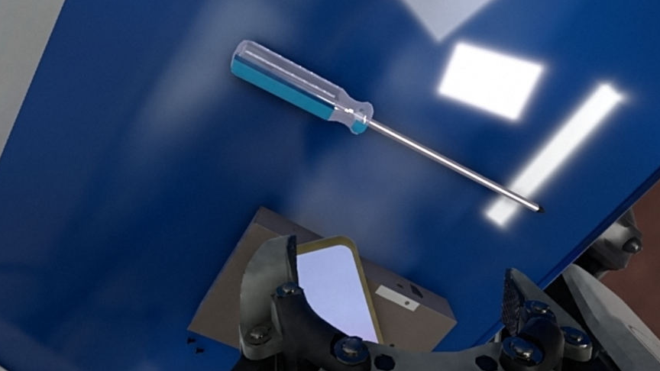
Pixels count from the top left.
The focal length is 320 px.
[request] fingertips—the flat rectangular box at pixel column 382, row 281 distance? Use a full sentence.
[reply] Right now, the flat rectangular box at pixel column 382, row 281 is 8.0 cm from the gripper tips.
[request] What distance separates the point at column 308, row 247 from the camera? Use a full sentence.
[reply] The estimated depth of the point at column 308, row 247 from the camera is 20.8 cm.
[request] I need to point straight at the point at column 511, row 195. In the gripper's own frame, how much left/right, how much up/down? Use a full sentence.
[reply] The in-plane displacement from the gripper axis to the point at column 511, row 195 amounts to 9.3 cm right and 2.4 cm up.
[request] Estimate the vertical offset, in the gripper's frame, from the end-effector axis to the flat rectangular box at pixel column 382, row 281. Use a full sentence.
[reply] The up/down offset of the flat rectangular box at pixel column 382, row 281 from the tool axis, in the tool frame, is 4.3 cm down.
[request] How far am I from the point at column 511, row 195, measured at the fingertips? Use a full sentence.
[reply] The point at column 511, row 195 sits 11.9 cm from the gripper's fingertips.
